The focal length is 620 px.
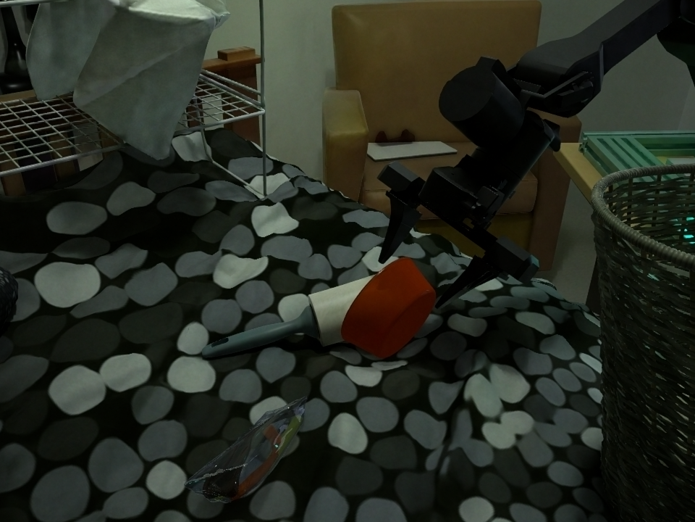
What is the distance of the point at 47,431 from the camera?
567mm

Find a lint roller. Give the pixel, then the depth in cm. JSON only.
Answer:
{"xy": [323, 317], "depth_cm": 68.6}

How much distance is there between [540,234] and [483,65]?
65.15 inches

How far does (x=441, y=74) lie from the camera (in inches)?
87.36

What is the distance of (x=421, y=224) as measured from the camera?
206.4cm

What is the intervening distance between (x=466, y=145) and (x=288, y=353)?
1767 millimetres

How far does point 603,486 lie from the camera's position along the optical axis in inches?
21.22

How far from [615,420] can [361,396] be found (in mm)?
238

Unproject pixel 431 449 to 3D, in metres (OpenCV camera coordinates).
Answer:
(0.077, 0.172, 0.572)

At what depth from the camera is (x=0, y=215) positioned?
918 millimetres

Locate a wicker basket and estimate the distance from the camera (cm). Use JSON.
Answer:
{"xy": [634, 483], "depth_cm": 48.0}

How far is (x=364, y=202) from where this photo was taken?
1960 millimetres

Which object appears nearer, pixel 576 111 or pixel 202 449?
pixel 202 449

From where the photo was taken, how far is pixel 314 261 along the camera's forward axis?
0.838m

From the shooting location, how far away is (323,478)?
0.535 metres

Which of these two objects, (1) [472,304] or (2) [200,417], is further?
(1) [472,304]

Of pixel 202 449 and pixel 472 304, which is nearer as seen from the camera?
pixel 202 449

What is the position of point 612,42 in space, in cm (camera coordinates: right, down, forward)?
(26.5, -21.9, 64.0)

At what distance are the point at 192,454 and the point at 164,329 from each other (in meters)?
0.185
